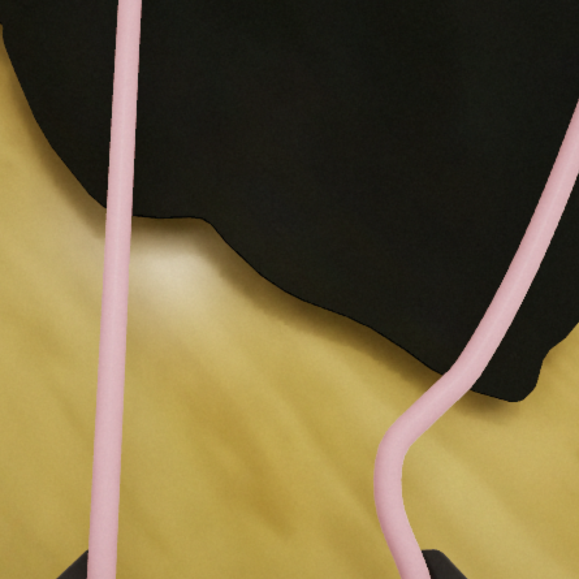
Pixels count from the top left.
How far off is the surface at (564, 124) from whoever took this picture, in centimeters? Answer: About 19.5 cm from the camera.
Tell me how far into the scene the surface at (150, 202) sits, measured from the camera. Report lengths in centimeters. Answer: Roughly 17.2 cm from the viewpoint.
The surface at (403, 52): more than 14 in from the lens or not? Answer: nope
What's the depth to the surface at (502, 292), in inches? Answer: Approximately 4.2 in.
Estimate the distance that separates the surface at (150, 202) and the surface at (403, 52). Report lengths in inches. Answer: About 3.1 in.
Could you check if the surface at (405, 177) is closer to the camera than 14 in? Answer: yep
